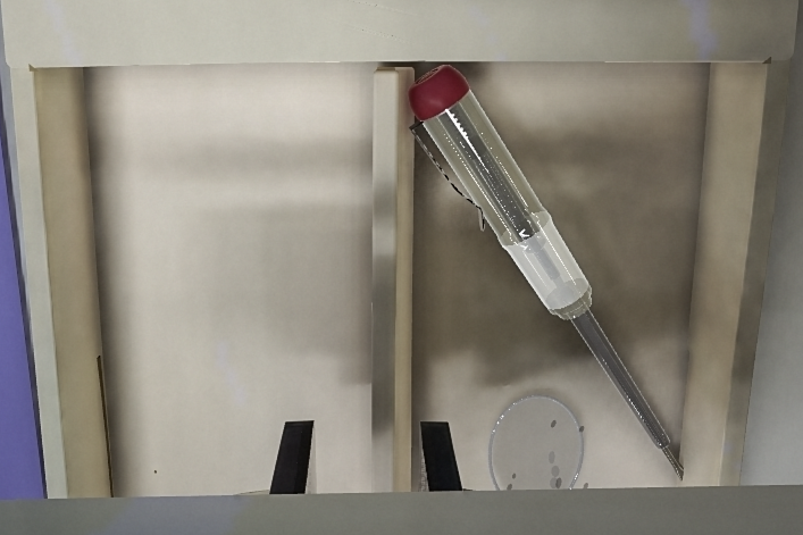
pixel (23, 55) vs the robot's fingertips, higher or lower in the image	higher
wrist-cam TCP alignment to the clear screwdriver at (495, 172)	right 0.03 metres / up 0.07 metres
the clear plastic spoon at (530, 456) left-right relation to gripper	right
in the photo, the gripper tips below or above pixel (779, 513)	above
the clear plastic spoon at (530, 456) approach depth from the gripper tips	0.03 metres
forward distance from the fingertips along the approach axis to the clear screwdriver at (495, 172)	0.02 metres
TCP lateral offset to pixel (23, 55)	left 0.08 metres
